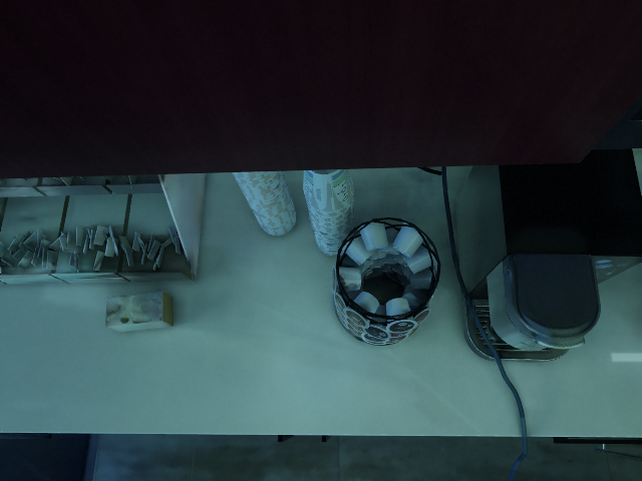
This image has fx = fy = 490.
**From where this photo was taken, how far away is the coffee pod carousel at (380,285)?**
39.8 inches

**Tell me how far into the scene the spot at pixel (392,272) sits, measured from the camera.**
37.3 inches

**farther from camera: the spot at pixel (488,106) than the blue cable at (524,440)?**
no

**Please compute the straight-line distance between the coffee pod carousel at (380,285) and the blue cable at (524,440).**
15.5 inches

